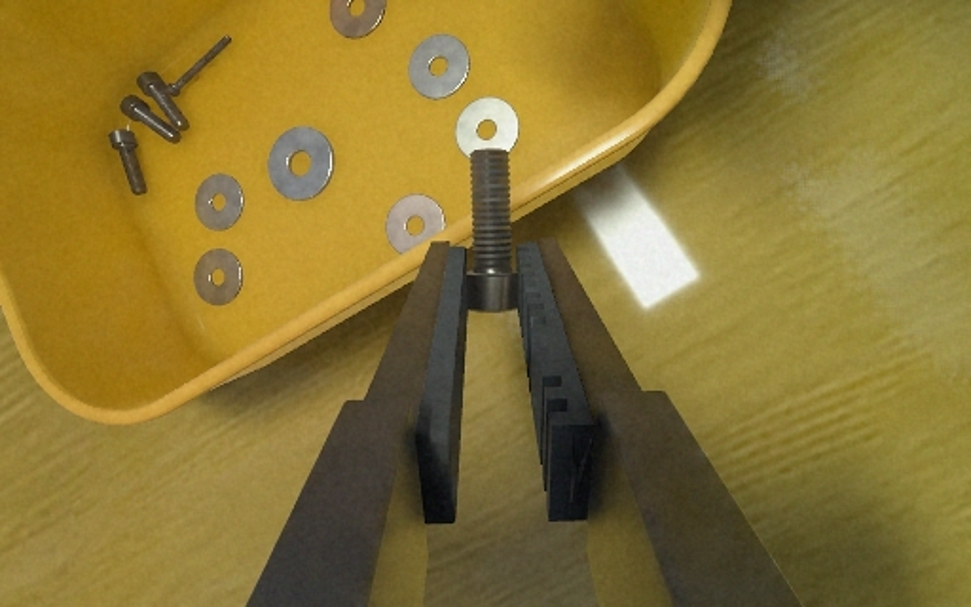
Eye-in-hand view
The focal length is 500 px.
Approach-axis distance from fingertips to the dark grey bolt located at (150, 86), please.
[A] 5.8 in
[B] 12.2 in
A
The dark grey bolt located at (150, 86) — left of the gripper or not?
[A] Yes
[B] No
A
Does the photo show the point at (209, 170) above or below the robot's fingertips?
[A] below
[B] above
B
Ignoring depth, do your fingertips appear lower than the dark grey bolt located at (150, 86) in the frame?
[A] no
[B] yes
B
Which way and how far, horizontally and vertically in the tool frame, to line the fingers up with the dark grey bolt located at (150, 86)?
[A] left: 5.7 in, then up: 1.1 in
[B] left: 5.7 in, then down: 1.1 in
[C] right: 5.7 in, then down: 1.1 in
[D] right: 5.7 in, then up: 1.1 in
A
